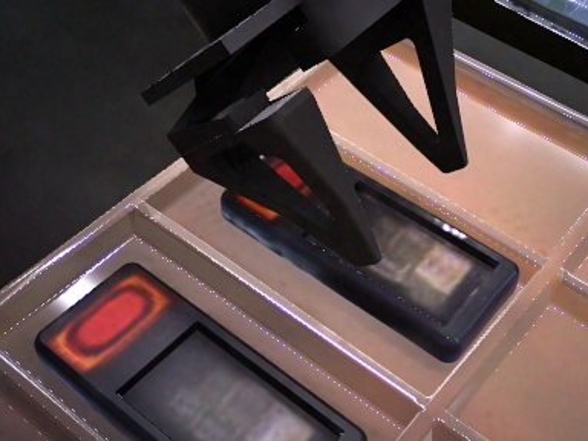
Pixel (83, 104): more than 100 inches from the lens or not?
[A] No
[B] Yes
A
What distance is pixel (254, 58) from the camera at?
[A] 30.3 inches
[B] 13.9 inches
[C] 6.4 inches
B
Which is the more faraway one, pixel (359, 218) or pixel (111, 63)?
[A] pixel (359, 218)
[B] pixel (111, 63)
B
Work out how far pixel (25, 166) is from the camera's viewpoint.
[A] 81.5 inches
[B] 56.3 inches
B
What is the Euclidean distance between pixel (83, 104) and pixel (111, 63)?
[A] 9.0 inches
[B] 4.4 inches
B
How far is it from pixel (359, 218) over to pixel (331, 267)?
[A] 10.1 inches
[B] 3.4 inches
[C] 2.0 inches
[D] 5.9 inches
C
If you stretched a string from pixel (254, 58) straight to pixel (239, 423), how long would it be?
[A] 1.2 inches
[B] 11.5 inches
[C] 2.6 inches
[D] 5.4 inches
D
How far into the scene is pixel (239, 423), counting from the camera?
[A] 50.1 inches
[B] 20.6 inches
[C] 13.2 inches
[D] 32.1 inches
C
